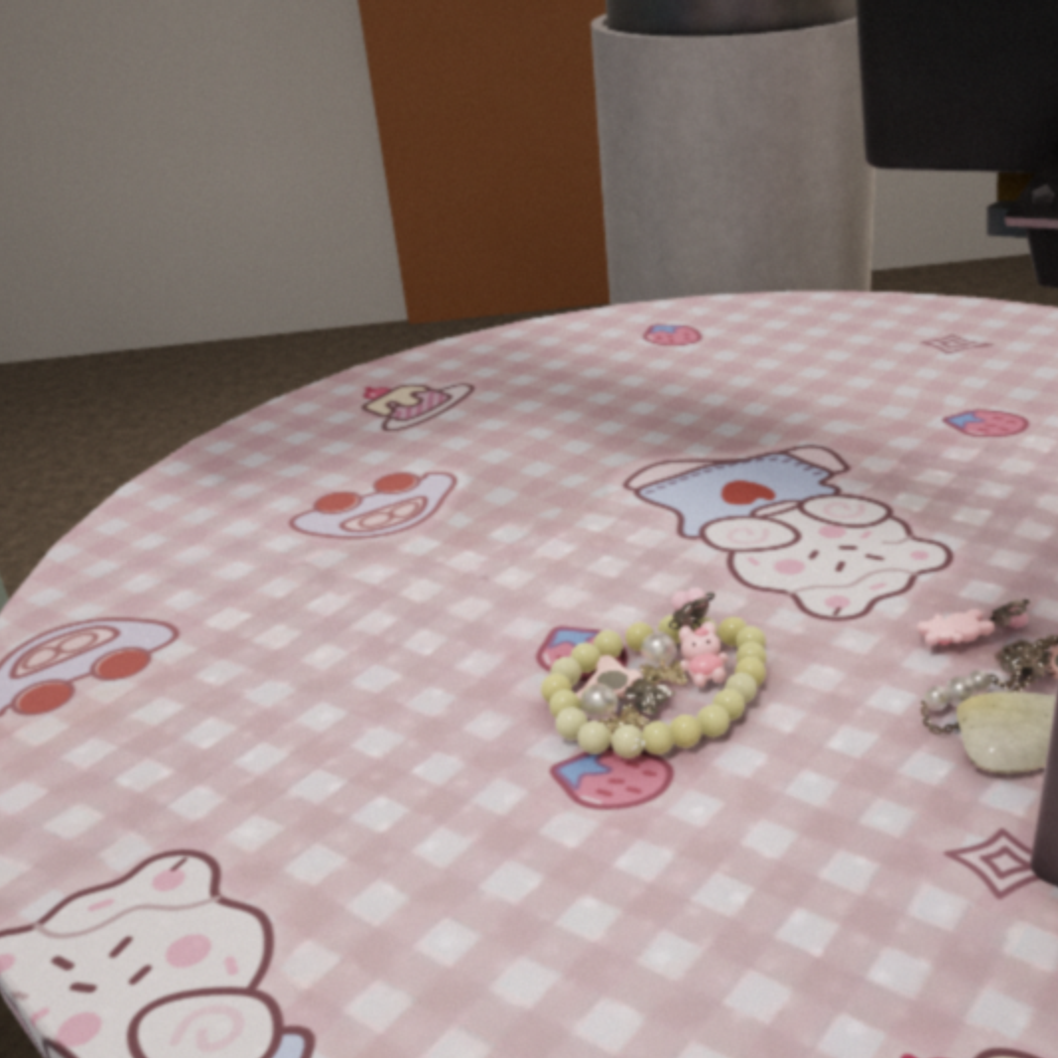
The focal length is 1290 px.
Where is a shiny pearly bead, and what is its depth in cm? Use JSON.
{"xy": [652, 650], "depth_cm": 41.1}
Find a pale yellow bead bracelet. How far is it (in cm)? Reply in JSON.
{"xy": [683, 729], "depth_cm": 37.6}
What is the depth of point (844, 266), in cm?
81.8
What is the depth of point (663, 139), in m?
0.765
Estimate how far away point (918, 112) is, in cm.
28.4
